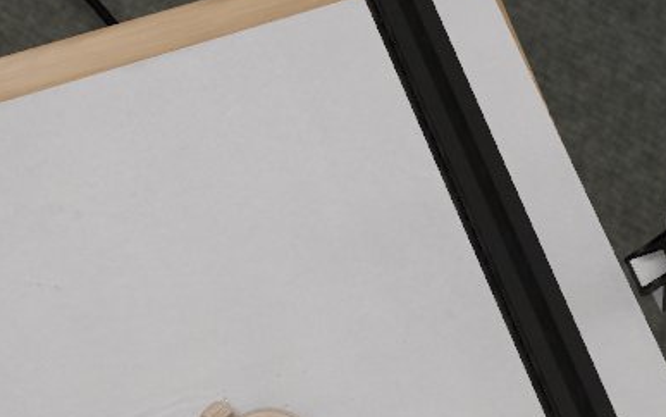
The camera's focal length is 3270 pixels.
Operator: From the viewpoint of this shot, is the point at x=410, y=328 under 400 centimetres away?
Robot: yep
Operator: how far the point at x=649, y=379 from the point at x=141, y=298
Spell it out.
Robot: forty-three centimetres
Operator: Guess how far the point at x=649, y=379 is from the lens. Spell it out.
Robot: two hundred seventy-two centimetres
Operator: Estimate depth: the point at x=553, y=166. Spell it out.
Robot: two hundred eighty-one centimetres
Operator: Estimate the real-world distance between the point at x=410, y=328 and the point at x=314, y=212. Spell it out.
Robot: thirteen centimetres
